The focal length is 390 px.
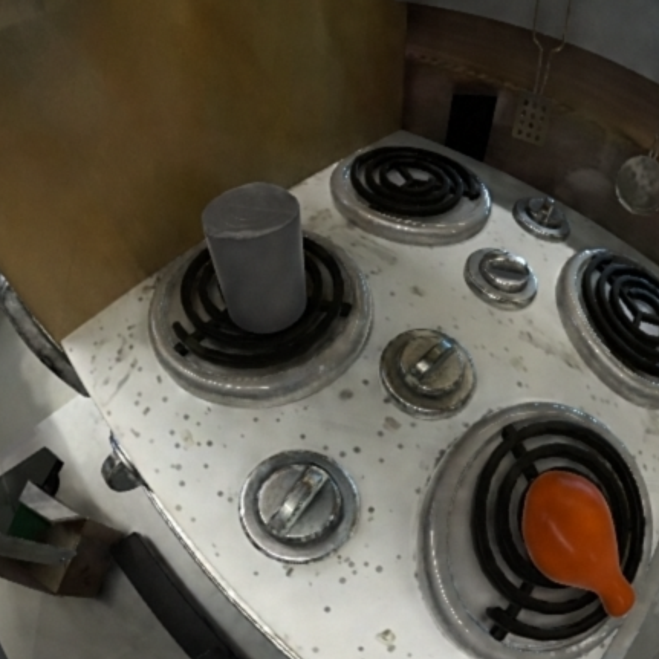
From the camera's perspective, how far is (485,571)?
0.128 meters

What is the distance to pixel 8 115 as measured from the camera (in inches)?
4.56

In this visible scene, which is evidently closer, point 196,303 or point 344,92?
point 196,303

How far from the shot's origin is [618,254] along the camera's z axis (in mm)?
248

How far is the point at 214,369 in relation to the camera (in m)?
0.194

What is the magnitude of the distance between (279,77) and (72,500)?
0.845 metres

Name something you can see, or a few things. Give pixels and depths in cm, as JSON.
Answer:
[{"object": "grey cylinder", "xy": [249, 246], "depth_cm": 14.9}, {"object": "stove knob", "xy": [295, 490], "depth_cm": 14.5}, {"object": "hanging utensil", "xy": [650, 185], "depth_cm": 19.6}, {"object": "hanging spatula", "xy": [537, 97], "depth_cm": 21.6}, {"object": "orange toy", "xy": [555, 531], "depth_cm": 11.1}]

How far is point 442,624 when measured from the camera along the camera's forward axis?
122mm

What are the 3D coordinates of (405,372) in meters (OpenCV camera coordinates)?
(0.038, 0.021, 0.188)

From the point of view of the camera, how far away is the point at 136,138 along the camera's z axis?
181 millimetres

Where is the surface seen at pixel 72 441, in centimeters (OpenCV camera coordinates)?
(-57.4, 26.1, 71.7)

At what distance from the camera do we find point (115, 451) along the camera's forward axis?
19.7cm

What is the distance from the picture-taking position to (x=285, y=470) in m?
0.158

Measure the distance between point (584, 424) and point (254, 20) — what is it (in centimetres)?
29.9

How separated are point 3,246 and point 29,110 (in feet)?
0.244

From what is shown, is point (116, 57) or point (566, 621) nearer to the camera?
point (566, 621)

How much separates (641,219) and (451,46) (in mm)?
226

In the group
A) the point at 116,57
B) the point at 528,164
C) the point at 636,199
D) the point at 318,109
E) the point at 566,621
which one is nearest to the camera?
the point at 566,621
